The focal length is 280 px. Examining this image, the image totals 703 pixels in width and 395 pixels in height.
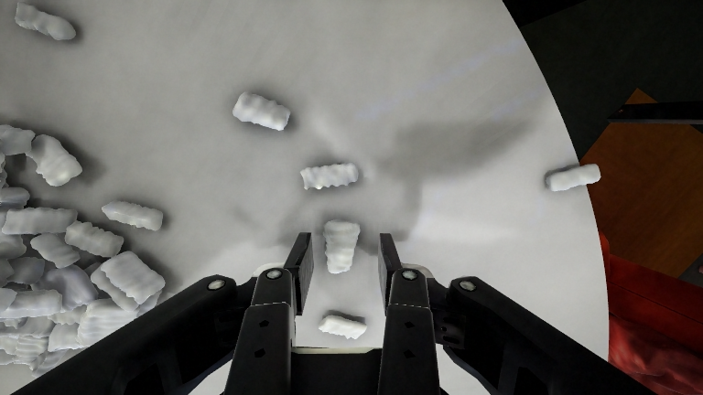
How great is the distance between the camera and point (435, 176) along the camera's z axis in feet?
0.474

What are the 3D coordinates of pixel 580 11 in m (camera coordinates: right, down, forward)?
(0.632, -0.513, 0.776)

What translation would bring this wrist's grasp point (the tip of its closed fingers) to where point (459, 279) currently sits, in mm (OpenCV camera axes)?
(41, 2, -49)

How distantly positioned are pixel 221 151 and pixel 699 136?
4.540 feet

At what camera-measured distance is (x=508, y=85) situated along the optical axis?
0.433ft

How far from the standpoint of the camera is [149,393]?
7.7 centimetres

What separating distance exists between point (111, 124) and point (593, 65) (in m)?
1.121

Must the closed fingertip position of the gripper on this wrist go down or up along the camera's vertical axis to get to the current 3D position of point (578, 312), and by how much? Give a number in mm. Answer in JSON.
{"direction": "down", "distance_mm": 43}

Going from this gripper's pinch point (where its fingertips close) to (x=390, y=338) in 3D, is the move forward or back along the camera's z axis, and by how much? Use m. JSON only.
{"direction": "back", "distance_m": 0.081}

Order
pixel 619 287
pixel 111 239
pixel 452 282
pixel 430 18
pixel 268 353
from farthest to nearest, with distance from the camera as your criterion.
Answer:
pixel 619 287
pixel 111 239
pixel 430 18
pixel 452 282
pixel 268 353

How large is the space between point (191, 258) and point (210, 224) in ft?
0.079

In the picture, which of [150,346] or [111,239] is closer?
[150,346]

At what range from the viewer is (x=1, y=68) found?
0.127m

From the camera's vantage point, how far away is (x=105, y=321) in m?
0.148

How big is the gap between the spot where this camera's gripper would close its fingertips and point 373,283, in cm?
3.3

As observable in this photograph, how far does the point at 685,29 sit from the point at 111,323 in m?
1.358

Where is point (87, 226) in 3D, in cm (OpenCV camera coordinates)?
(-13.5, 1.5, 14.4)

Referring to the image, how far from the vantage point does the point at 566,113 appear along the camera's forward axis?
857 mm

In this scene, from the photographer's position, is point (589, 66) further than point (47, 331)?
Yes

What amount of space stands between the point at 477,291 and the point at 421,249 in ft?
0.216

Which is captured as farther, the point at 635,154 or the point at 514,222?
the point at 635,154

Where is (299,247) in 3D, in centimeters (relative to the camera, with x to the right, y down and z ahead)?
(-2.3, 2.2, 12.6)

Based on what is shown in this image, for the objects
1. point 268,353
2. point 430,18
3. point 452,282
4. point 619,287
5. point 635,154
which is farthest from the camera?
point 635,154

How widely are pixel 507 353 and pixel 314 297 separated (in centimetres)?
11.1

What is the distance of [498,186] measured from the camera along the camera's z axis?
0.481 feet

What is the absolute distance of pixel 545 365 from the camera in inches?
2.64

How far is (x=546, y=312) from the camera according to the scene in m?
0.171
